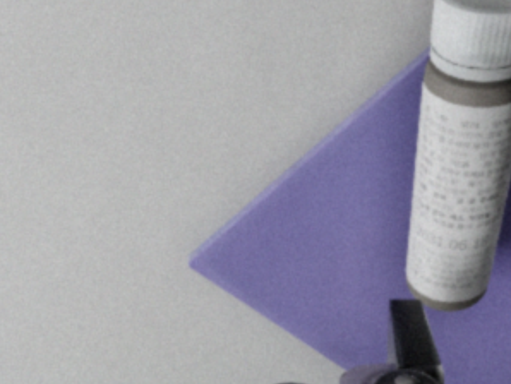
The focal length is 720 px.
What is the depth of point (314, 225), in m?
0.19
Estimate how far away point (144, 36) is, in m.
0.15
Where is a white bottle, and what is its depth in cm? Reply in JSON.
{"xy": [450, 165], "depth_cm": 15.4}
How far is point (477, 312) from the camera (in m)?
0.22
